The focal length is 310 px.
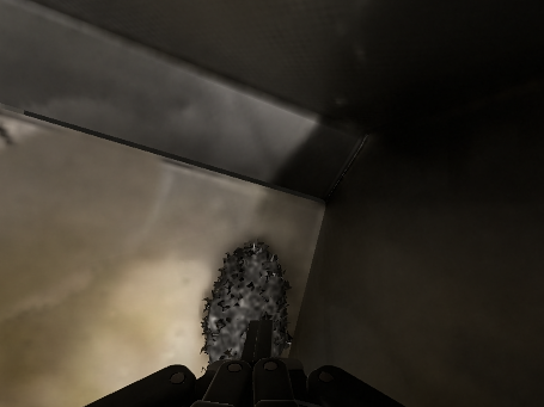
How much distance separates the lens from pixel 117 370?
187 mm

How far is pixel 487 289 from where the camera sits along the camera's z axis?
0.11 metres

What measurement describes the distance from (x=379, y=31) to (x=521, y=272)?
9.3cm

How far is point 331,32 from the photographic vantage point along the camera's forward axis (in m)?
0.11

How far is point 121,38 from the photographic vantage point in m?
0.15

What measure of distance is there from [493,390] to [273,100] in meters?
0.16

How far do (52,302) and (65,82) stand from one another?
0.12 m

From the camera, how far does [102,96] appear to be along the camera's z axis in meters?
0.16

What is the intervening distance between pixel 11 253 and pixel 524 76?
25.1 centimetres

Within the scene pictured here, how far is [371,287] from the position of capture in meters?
0.16

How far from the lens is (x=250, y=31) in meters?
0.12

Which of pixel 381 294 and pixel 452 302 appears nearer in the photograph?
pixel 452 302

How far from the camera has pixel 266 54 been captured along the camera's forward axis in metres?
0.14

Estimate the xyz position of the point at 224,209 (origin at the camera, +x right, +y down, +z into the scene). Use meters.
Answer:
(-0.031, 0.004, 0.201)

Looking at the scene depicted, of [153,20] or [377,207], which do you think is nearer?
[153,20]

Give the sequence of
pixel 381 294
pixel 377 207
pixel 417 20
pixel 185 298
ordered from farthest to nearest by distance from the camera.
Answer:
1. pixel 185 298
2. pixel 377 207
3. pixel 381 294
4. pixel 417 20

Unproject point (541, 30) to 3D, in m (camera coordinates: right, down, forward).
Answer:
(0.079, -0.051, 0.089)

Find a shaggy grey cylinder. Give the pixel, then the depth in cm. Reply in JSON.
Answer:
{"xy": [228, 312], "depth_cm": 19.0}
